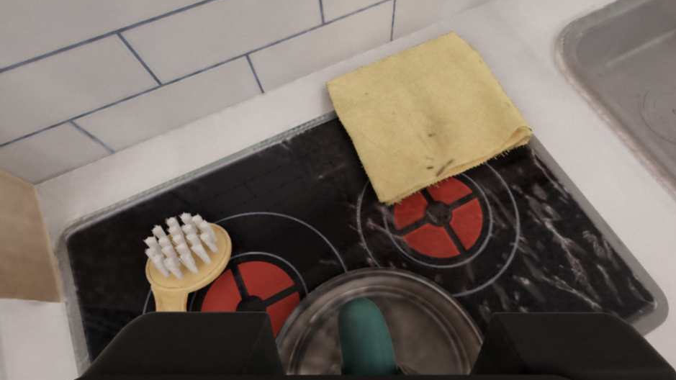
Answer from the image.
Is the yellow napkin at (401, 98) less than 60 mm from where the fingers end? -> No
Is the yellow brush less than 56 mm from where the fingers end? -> No
